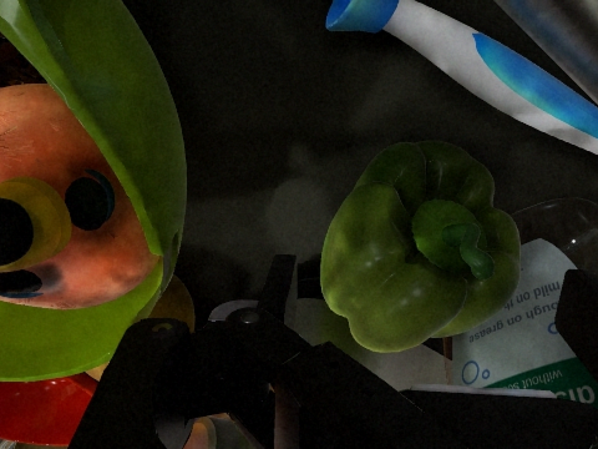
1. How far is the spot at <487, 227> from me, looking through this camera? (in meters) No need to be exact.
Relative to the camera, the spot at <487, 227> sits at a depth of 0.19 meters.
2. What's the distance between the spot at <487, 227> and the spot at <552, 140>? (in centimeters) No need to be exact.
As the crow flies, the spot at <487, 227> to the spot at <552, 140> is 5 centimeters.
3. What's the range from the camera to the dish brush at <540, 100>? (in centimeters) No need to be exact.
The range from the camera to the dish brush at <540, 100> is 17 centimeters.
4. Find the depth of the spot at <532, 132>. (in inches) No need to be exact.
The camera sees the spot at <532, 132> at a depth of 8 inches.
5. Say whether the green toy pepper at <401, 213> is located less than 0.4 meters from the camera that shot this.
yes
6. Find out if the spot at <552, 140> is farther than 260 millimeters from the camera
no
